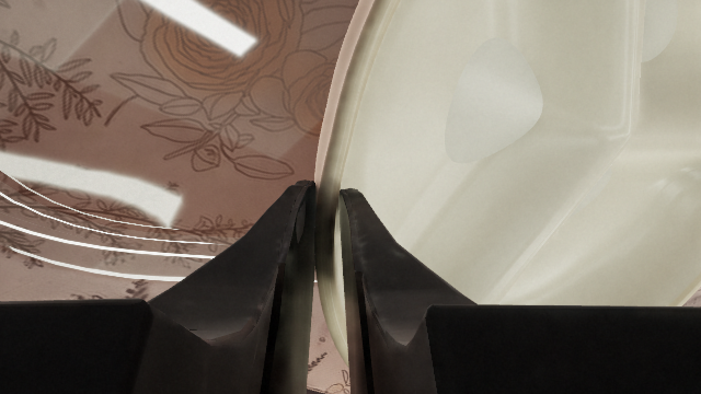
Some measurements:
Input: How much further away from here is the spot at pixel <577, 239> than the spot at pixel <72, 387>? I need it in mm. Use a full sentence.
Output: Depth-wise, the spot at pixel <577, 239> exceeds the spot at pixel <72, 387> by 216 millimeters.
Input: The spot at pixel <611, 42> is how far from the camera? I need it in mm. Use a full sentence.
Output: The camera depth at the spot at pixel <611, 42> is 169 millimeters.
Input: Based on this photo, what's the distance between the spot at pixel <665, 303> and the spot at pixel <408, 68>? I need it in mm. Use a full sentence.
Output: The estimated distance from the spot at pixel <408, 68> to the spot at pixel <665, 303> is 161 millimeters.
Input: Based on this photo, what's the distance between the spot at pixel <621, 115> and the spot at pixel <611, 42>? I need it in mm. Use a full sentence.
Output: The distance from the spot at pixel <621, 115> to the spot at pixel <611, 42> is 24 millimeters.
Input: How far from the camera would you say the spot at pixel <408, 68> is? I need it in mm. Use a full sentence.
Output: From where the picture was taken, the spot at pixel <408, 68> is about 165 millimeters away.
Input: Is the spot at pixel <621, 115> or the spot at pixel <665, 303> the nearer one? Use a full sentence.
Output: Comparing the spot at pixel <621, 115> with the spot at pixel <665, 303>, the nearer to the camera is the spot at pixel <621, 115>.
